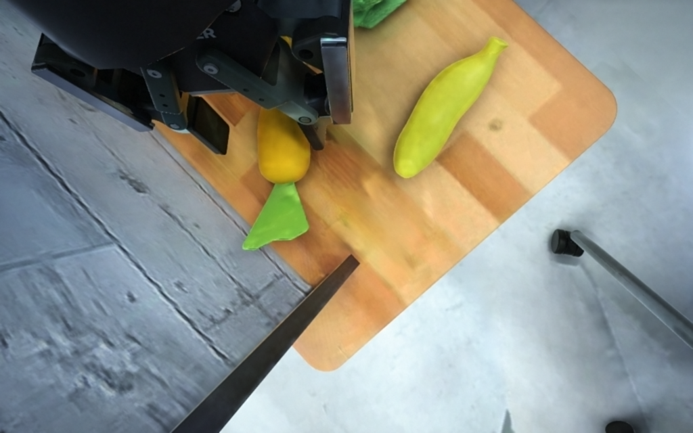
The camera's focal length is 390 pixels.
Question: Let me know the depth of the orange carrot at (287,212). Use cm. A rough figure will do.
Answer: Somewhere near 26 centimeters.

Question: quick check: the spot at (204,50) or the spot at (133,88) closer to cam?
Answer: Closer: the spot at (204,50)

Question: Give an estimate of the distance between the spot at (269,139) and the yellow banana at (419,142). Use cm. A rough figure will do.
Answer: roughly 10 centimeters

Question: Which is further into the scene, the spot at (614,253) or the yellow banana at (419,142)?
Answer: It would be the spot at (614,253).

Question: So how far away from us is the spot at (287,321) in this picture? Use cm. A rough figure will do.
Answer: Depth: 18 centimeters.

Question: What's farther from the viewpoint: the spot at (269,139) or the spot at (639,126)?
Answer: My answer is the spot at (639,126).

Question: Estimate the camera's range to the spot at (231,267). Use cm. A rough figure will do.
Answer: It's 26 centimeters away.

Question: Straight-line distance, the spot at (287,321) to the orange carrot at (287,212)? Use cm. A rough figure will do.
Answer: Just about 10 centimeters.

